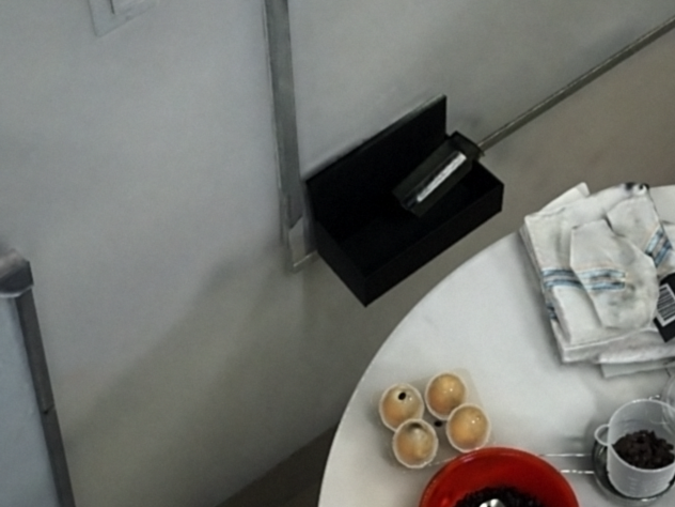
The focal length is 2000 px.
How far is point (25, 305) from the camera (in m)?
2.017
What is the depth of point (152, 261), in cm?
219.5
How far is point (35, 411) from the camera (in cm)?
219.5
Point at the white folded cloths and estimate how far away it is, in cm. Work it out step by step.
Pixel: (638, 243)
Endpoints: (602, 219), (670, 340)
Apparent size = √((670 − 602)² + (340 − 219)²) = 139 px
Actual size ≈ 15.3 cm
Depth = focal length × actual size / apparent size = 2000 × 15.3 / 139 = 220.1 cm
